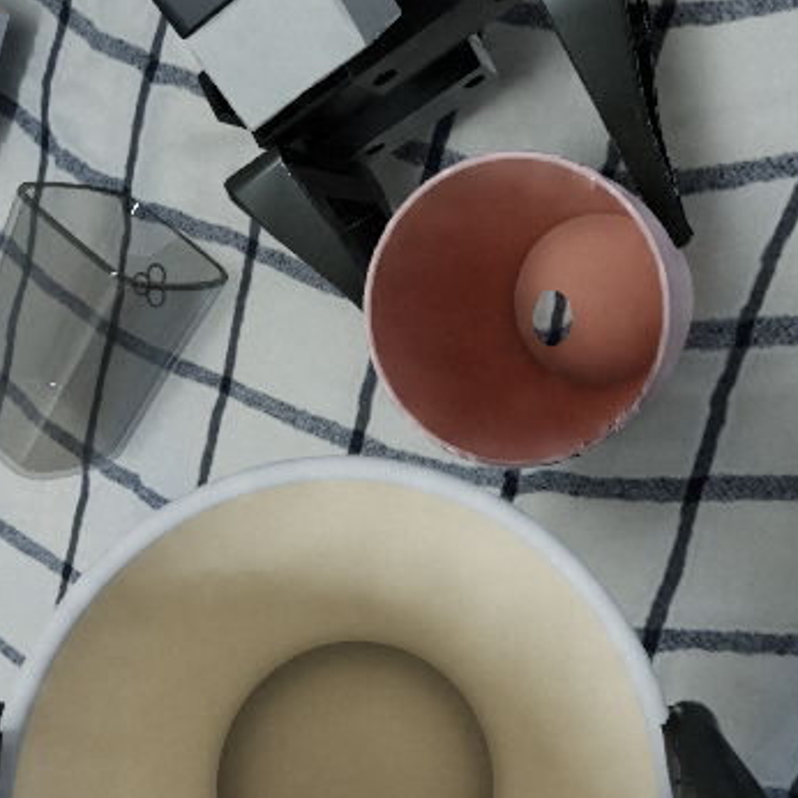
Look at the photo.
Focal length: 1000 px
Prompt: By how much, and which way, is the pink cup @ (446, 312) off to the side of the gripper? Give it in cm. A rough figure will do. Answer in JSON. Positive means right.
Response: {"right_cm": 2}

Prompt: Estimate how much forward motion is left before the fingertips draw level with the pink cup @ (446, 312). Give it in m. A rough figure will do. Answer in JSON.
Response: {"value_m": 0.17}

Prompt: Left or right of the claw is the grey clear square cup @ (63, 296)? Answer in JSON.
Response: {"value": "left"}

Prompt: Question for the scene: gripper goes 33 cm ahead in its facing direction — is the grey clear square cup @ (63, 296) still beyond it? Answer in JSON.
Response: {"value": false}

